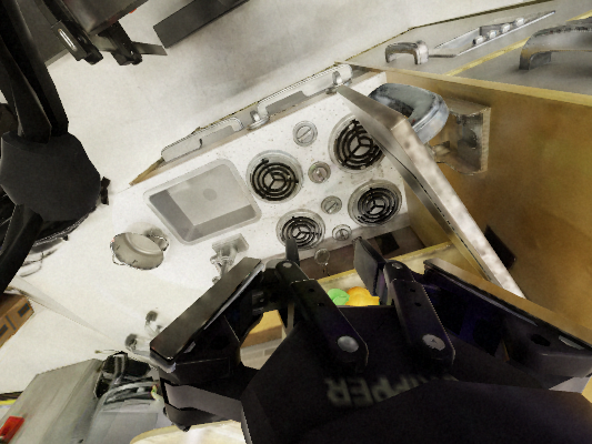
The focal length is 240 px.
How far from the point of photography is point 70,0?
281 mm

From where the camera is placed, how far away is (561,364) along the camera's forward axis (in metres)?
0.075

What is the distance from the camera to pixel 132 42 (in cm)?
37.2

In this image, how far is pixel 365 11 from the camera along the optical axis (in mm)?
844

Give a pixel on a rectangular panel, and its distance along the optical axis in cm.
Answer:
(385,109), 13.5 cm

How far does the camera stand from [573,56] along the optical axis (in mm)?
219

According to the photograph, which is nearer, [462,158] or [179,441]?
[462,158]

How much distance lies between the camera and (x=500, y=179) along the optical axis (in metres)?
0.255

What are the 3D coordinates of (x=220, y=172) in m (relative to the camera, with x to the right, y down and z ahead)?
(-0.199, -0.129, 0.627)

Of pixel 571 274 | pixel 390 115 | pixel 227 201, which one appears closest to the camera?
pixel 390 115

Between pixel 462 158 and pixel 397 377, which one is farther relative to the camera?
pixel 462 158

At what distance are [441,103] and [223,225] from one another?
23.28 inches

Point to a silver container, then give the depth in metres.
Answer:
(141,254), 0.672 metres

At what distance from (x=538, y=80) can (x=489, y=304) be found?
227 millimetres

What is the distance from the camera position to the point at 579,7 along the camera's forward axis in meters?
0.326

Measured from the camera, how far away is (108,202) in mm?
1209

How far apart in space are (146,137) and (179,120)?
6.97 inches

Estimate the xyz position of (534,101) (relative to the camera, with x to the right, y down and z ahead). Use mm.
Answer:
(179, -91, 188)

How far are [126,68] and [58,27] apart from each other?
0.834m
